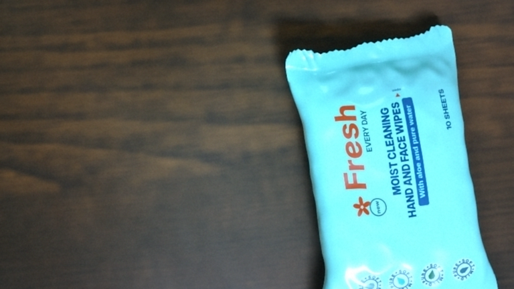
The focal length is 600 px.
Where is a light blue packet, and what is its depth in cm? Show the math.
Position in the image: (400, 118)
Endpoints: (312, 183), (467, 157)
Size in pixels = sqrt((467 - 312)^2 + (183 - 157)^2) = 157 px
Actual size ≈ 6.7 cm
Depth = focal length * actual size / size in pixels = 600 * 6.7 / 157 = 25.6 cm
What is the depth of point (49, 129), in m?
0.278
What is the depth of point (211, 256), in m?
0.274
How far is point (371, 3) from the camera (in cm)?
28.4
